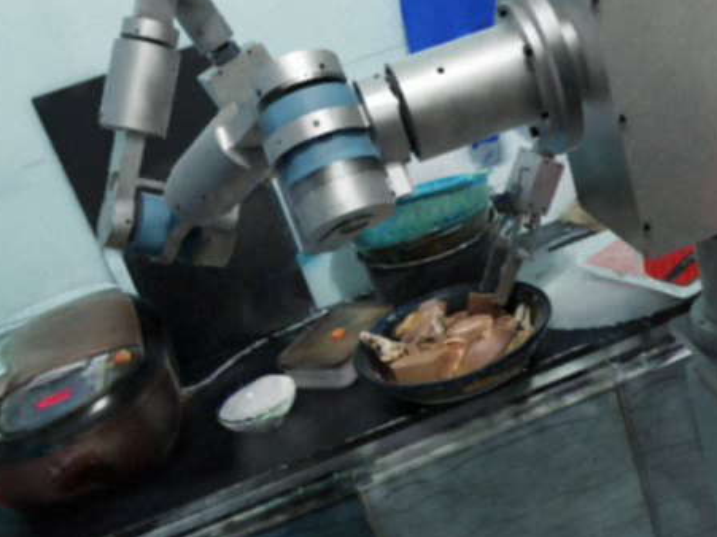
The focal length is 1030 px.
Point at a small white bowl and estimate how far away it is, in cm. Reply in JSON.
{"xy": [275, 388], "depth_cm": 153.3}
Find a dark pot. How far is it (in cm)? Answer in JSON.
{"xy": [452, 231], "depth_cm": 158.8}
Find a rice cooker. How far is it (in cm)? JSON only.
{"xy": [118, 417], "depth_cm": 138.5}
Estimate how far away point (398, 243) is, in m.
1.577
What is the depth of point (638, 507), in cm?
159.2
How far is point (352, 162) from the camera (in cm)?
86.7
